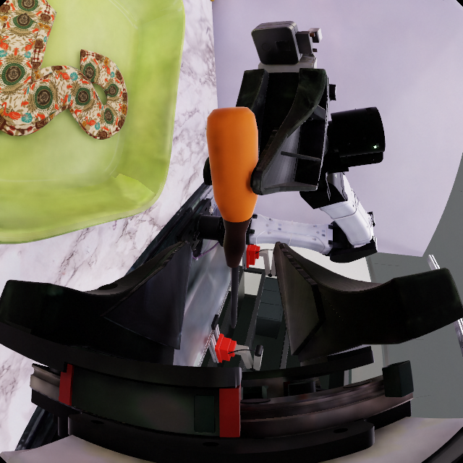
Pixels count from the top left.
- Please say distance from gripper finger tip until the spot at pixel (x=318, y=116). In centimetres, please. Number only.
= 11.4
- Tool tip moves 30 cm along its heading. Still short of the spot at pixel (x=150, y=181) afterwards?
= No.
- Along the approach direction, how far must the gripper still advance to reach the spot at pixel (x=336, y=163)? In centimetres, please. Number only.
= 14.4
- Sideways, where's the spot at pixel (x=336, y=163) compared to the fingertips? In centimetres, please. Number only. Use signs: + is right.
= 14.1
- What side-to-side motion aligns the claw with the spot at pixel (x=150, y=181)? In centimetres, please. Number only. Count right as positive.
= -10.6
